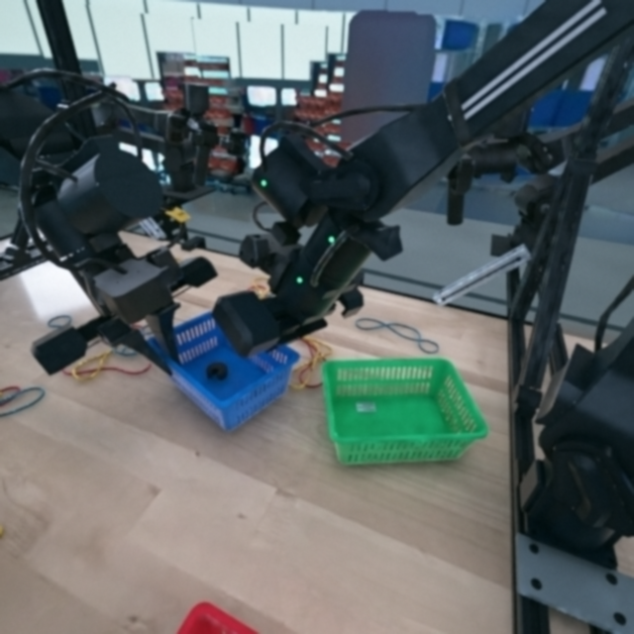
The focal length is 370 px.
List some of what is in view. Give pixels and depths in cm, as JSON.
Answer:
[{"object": "green basket", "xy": [398, 433], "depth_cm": 42.2}]

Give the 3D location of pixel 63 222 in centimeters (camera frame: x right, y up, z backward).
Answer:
(-22.4, 8.4, -33.1)

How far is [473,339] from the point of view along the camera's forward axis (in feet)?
1.902

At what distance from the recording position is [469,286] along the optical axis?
2.031 feet

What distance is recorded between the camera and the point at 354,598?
0.293 metres

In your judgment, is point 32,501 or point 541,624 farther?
point 32,501

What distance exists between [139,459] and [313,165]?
338 millimetres

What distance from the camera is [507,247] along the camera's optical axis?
822 millimetres

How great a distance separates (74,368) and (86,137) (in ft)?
1.737

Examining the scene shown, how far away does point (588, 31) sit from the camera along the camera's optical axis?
0.589ft

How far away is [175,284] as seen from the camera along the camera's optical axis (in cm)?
40.4

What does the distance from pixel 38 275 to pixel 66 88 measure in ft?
1.159

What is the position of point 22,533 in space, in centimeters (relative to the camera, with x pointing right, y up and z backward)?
(-25.5, -18.7, -32.4)

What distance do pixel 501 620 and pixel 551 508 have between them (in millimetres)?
92

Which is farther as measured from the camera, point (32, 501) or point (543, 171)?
point (543, 171)

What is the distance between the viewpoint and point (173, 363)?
41.0 centimetres

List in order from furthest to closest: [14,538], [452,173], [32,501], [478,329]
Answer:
[452,173], [478,329], [32,501], [14,538]

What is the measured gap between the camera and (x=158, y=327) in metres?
0.397
